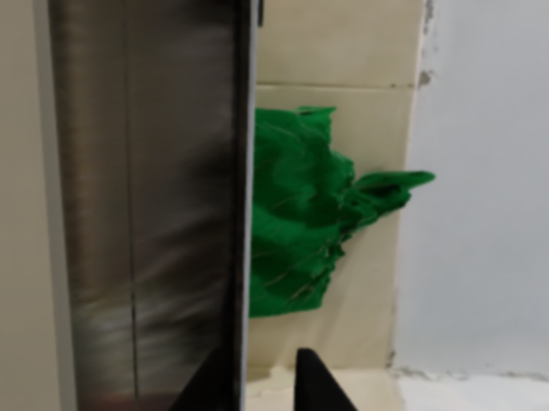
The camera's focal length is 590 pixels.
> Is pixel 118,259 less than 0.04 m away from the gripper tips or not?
nope
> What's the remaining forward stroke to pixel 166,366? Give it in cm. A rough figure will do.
3 cm
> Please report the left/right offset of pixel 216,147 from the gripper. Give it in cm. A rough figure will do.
left by 1 cm
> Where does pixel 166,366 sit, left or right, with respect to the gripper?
left
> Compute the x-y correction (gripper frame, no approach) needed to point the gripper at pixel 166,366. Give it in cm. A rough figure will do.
left by 3 cm and down by 3 cm
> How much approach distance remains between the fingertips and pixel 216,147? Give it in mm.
40 mm
